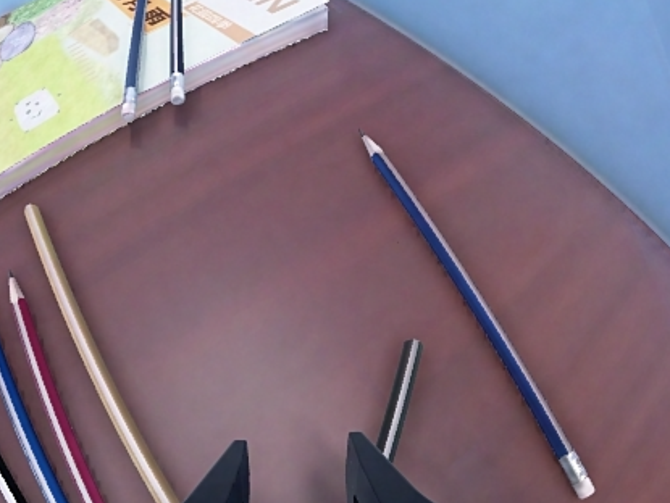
From the red pencil at (55, 421) to the illustrated picture book at (36, 102) it is 17 cm.
From where the picture was taken, the red pencil at (55, 421) is about 15 cm away.
The illustrated picture book at (36, 102) lies at roughly 21 cm from the camera.
Comparing pixel (294, 115) with pixel (100, 266), the object at greater depth is pixel (294, 115).
From the lens, pixel (410, 302) is about 19 cm away.
The camera is separated from pixel (352, 253) by 20 cm.
The z-distance from the camera to pixel (407, 434) is 16 cm.
